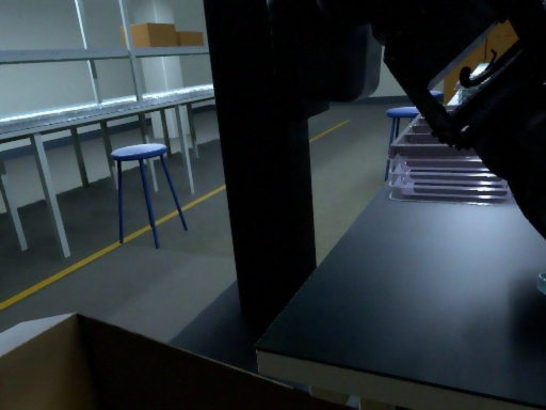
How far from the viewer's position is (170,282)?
215.4 cm

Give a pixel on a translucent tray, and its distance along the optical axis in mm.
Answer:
(414, 167), 658 mm

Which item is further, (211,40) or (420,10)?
(211,40)

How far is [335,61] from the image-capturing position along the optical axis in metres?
0.860

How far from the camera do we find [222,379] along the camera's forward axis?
53.4 centimetres

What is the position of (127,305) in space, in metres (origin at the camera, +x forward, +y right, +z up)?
(1.973, -0.650, -0.450)

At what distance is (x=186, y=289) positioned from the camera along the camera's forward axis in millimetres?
2067

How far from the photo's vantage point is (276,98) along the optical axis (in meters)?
0.943

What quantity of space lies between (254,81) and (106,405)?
685 millimetres

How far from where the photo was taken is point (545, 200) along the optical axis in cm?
39.8

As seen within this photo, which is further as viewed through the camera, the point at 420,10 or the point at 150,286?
the point at 150,286

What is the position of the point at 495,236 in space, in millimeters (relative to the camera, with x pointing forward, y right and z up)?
(526, 265, -37)

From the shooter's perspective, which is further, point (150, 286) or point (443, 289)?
point (150, 286)

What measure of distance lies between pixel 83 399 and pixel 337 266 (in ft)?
1.591

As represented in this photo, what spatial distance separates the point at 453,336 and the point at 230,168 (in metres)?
0.781

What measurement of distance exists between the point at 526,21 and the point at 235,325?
1.017m

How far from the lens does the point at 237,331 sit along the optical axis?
1.156 metres

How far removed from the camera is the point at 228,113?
1022 millimetres
